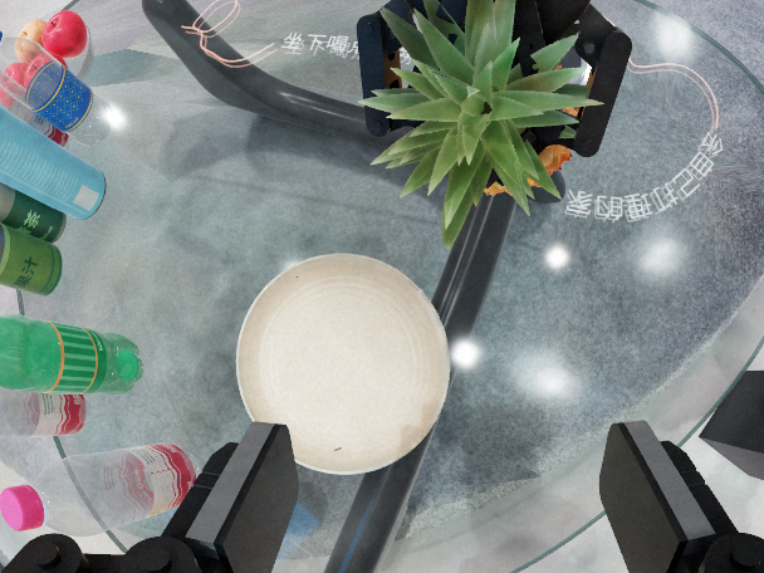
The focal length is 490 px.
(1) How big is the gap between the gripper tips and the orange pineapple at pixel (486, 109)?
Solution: 0.141 m
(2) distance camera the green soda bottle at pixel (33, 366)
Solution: 0.275 m
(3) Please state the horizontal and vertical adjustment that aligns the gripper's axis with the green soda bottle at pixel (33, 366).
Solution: 0.317 m left; 0.098 m down
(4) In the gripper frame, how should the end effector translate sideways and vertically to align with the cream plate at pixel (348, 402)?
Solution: 0.085 m left; 0.174 m down
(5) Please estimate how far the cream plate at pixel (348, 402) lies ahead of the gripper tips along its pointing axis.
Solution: 0.284 m
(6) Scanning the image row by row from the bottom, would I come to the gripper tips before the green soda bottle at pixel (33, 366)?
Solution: yes
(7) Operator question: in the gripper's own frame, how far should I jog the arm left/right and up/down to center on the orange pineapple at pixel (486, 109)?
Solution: 0.016 m right; 0.073 m up
